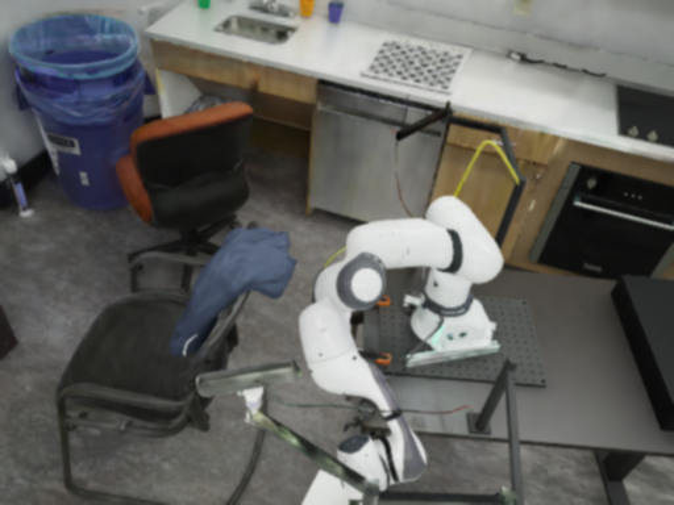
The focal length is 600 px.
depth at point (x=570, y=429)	154 cm
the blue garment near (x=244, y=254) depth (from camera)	159 cm
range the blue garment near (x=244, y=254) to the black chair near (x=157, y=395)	65 cm
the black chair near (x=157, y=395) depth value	192 cm
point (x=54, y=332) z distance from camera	258 cm
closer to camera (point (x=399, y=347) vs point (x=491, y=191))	point (x=399, y=347)
